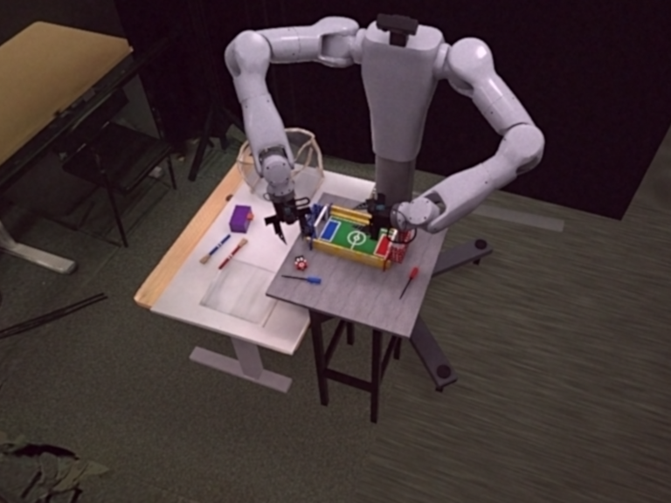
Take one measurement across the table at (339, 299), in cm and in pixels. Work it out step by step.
Real size ≈ 45.1 cm
Opposite edges: (274, 277), (414, 326)
Size in the image = √((414 - 274)² + (326 - 277)²) = 148 px
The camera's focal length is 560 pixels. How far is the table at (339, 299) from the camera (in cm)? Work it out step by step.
Distance from the camera = focal length × real size / size in the image = 560 × 45.1 / 148 = 170.6 cm
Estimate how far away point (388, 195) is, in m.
2.004
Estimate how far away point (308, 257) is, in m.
1.771
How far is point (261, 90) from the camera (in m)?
1.516
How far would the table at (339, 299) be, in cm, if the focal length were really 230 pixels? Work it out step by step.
Distance from the camera = focal length × real size / size in the image = 230 × 45.1 / 148 = 70.1 cm
